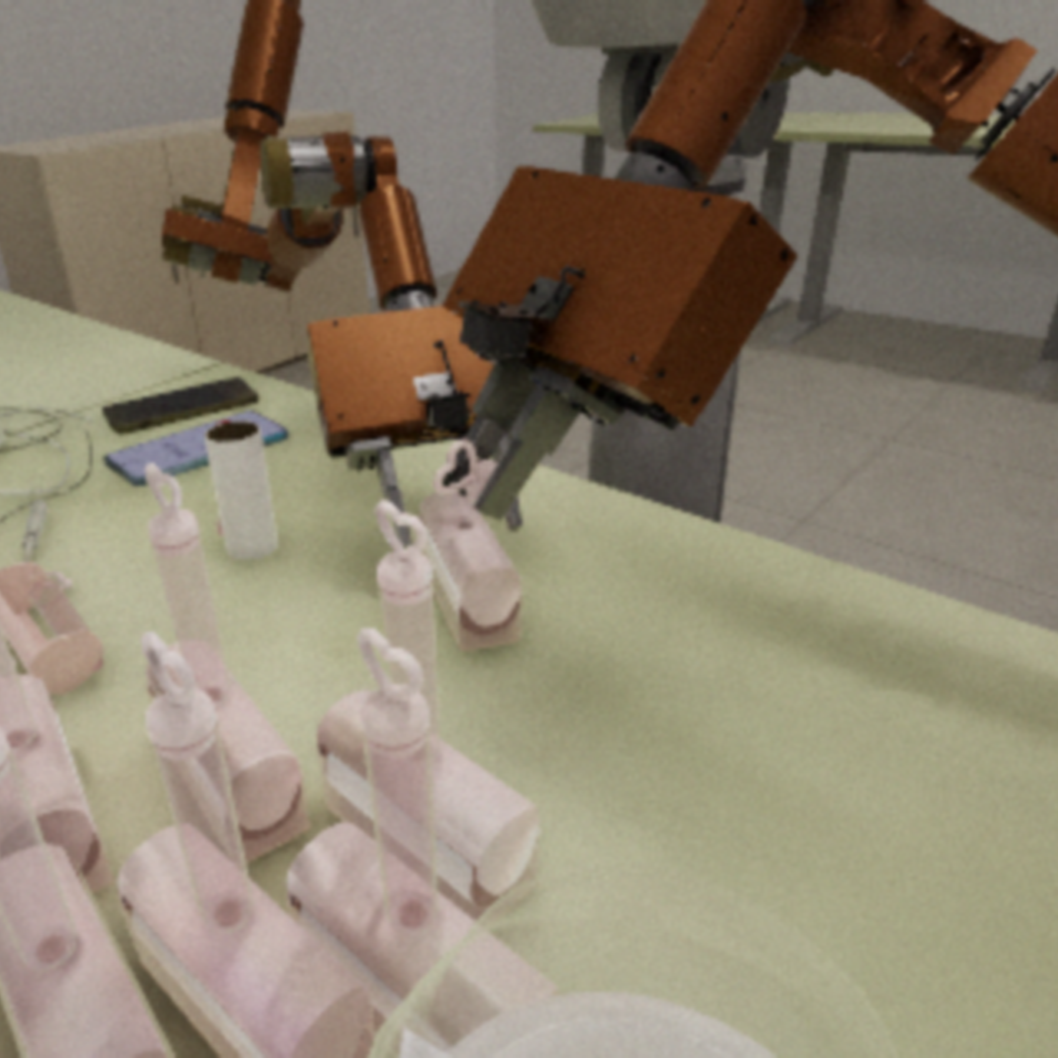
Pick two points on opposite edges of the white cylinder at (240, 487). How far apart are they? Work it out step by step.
True size ≈ 10.5 cm
Edge pixels: (230, 423), (253, 558)
Size in pixels = sqrt((253 - 230)^2 + (558 - 423)^2) = 137 px
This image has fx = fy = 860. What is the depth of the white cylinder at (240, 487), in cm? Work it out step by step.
Depth = focal length * true size / size in pixels = 860 * 10.5 / 137 = 65.9 cm
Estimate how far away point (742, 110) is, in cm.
38.6
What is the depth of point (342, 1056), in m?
0.317
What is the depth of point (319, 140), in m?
0.628
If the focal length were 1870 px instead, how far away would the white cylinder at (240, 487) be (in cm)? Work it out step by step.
Depth = focal length * true size / size in pixels = 1870 * 10.5 / 137 = 143.3 cm
